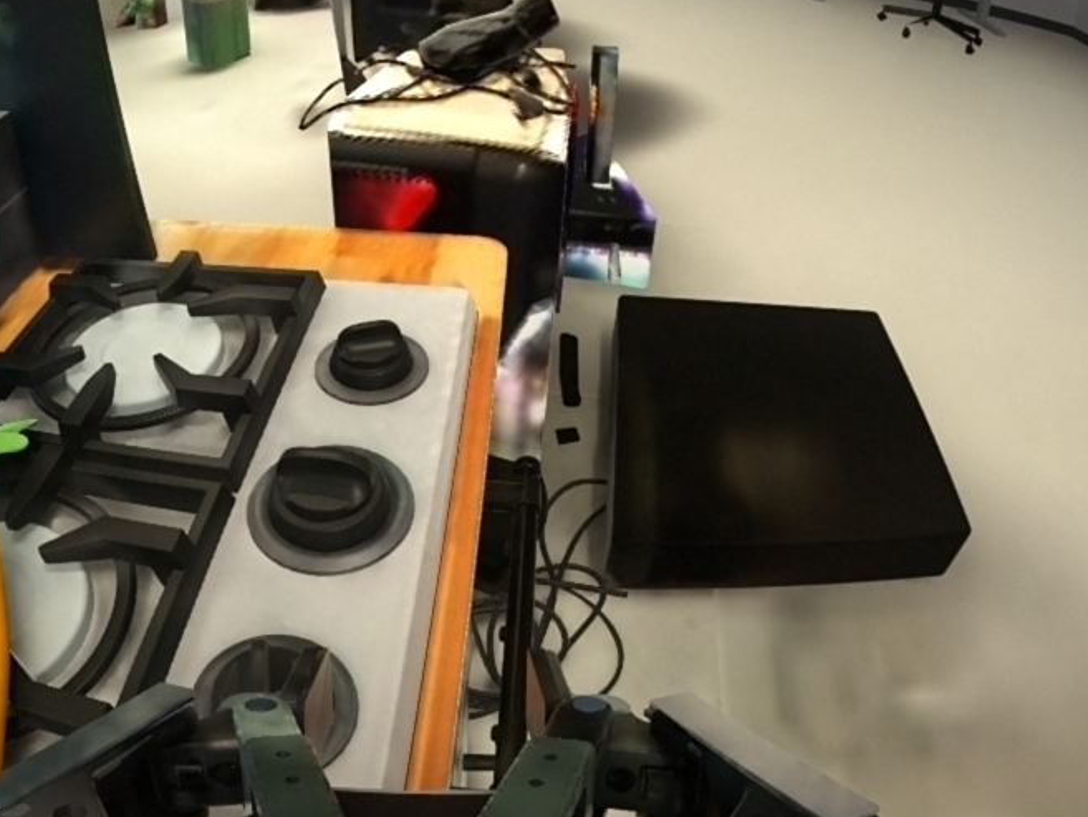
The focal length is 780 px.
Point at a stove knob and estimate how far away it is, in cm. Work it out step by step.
Location: (353, 512)
Edge pixels: (268, 497), (392, 502)
Apparent span = √((392 - 268)² + (502 - 497)²) = 124 px
True span ≈ 4.3 cm
Depth = focal length × true span / apparent span = 780 × 4.3 / 124 = 27.0 cm
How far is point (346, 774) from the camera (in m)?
0.184
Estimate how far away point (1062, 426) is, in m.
1.087
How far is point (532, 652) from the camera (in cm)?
18.0
